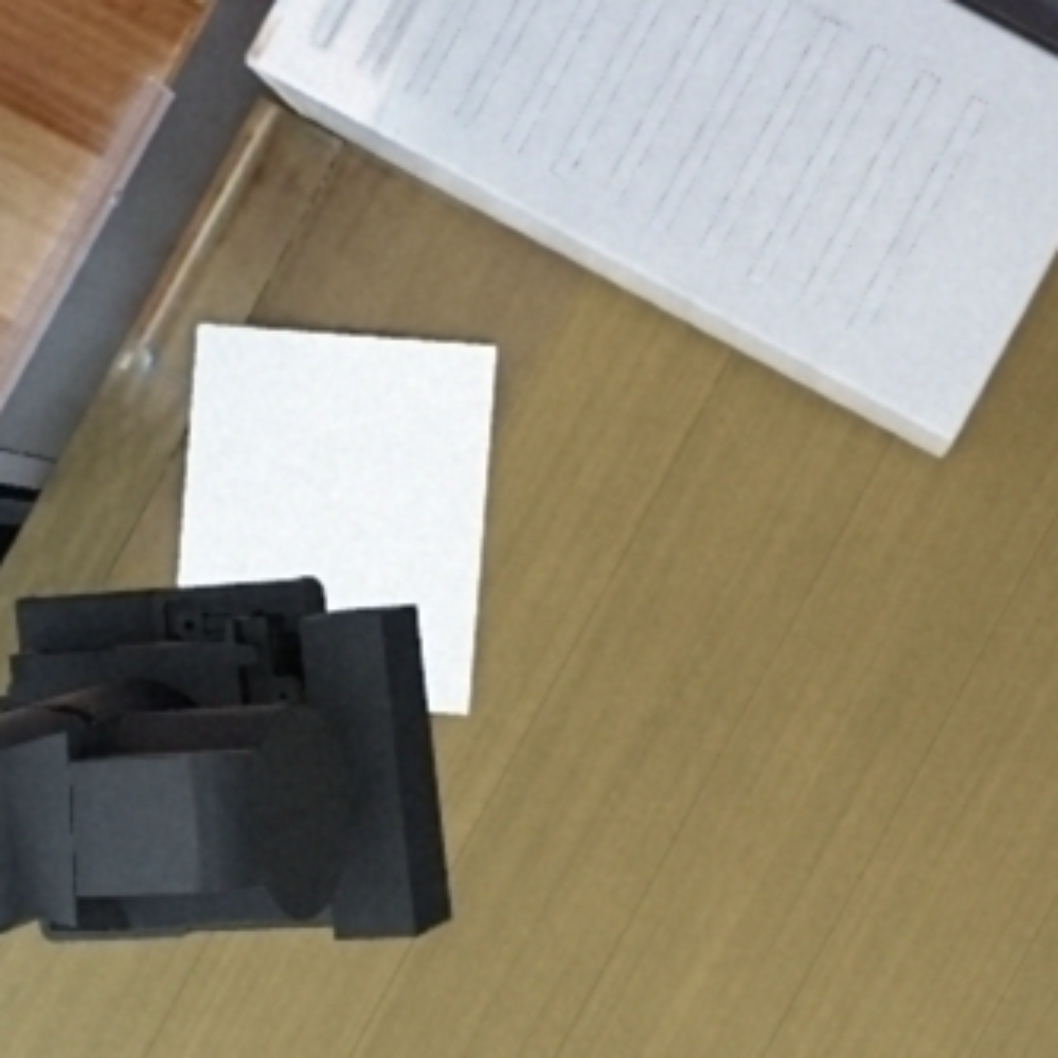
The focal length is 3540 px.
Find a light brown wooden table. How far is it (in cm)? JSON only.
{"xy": [106, 449], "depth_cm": 135.3}
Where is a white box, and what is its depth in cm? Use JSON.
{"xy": [859, 182], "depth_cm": 123.1}
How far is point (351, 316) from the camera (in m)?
1.36
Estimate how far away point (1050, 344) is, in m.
1.35
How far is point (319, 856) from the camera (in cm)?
93.6
